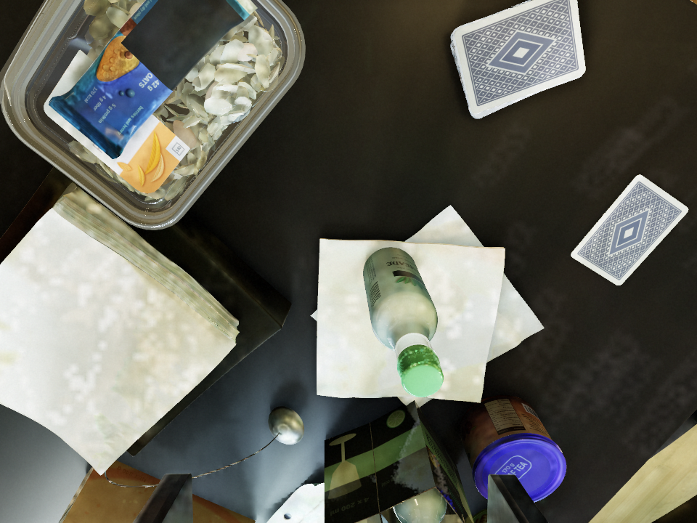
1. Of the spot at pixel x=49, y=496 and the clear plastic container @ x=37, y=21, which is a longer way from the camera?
The spot at pixel x=49, y=496, I'd say.
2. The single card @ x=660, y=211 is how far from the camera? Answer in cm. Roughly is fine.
I'd say 42 cm.
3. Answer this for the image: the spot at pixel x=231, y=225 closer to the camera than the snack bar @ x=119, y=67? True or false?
False.
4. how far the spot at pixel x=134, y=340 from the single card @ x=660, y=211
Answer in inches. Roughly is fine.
I get 18 in.
